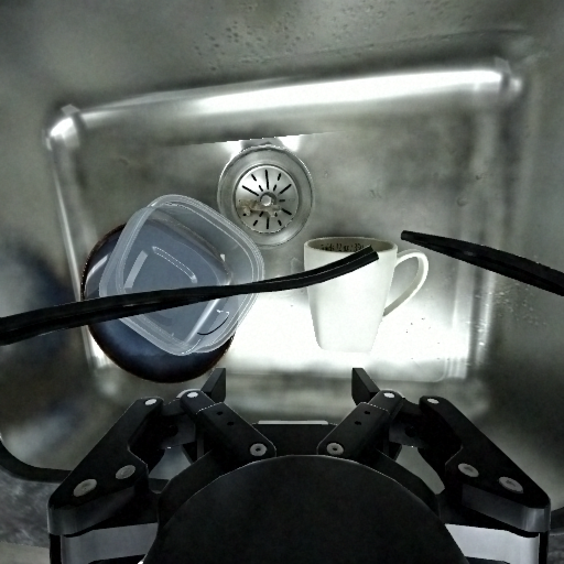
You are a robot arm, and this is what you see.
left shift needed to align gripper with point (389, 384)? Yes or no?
no
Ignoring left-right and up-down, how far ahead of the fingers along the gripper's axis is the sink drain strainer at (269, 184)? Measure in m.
0.152 m
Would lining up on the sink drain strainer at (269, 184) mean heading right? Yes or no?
no
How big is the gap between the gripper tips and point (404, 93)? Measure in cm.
30.1 cm
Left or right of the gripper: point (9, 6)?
left
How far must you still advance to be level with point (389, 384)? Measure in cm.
14.4 cm
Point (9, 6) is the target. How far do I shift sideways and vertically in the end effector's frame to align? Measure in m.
0.199 m to the left, 0.264 m up
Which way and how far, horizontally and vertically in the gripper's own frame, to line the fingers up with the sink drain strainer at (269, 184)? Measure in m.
0.021 m to the left, 0.187 m up
